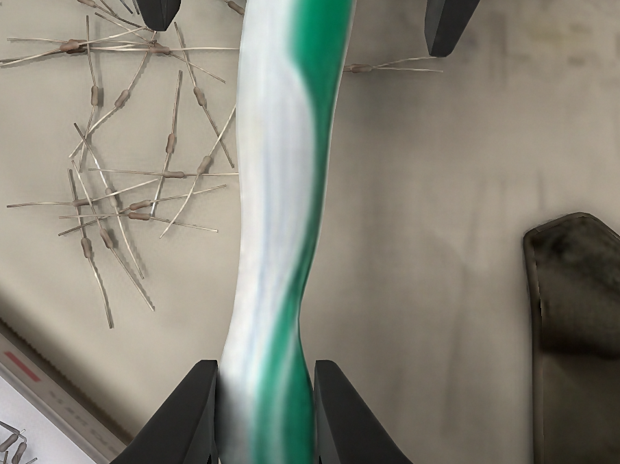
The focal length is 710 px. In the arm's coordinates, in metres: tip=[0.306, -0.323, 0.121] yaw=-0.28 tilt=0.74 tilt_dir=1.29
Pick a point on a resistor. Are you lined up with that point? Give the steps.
Resistor: at (157, 50)
Spot straight below the gripper: (273, 387)
Gap right in the image ≈ -0.041 m
Gap up in the image ≈ 0.113 m
Image right, in the arm's axes = (cos(yaw), sin(yaw)) = (cos(-0.28), sin(-0.28)) = (0.961, -0.276)
Image up, in the arm's axes = (-sin(yaw), cos(yaw)) = (0.276, 0.961)
Move = gap right * image right + gap up * image up = -0.041 * (0.961, -0.276) + 0.113 * (0.276, 0.961) = (-0.008, 0.120) m
Goal = tip + move = (0.306, -0.323) + (-0.008, 0.120) = (0.298, -0.203) m
Length of the move = sqrt((-0.008)^2 + 0.120^2) = 0.120 m
Lined up (within 0.02 m)? 0.120 >= 0.02, so no
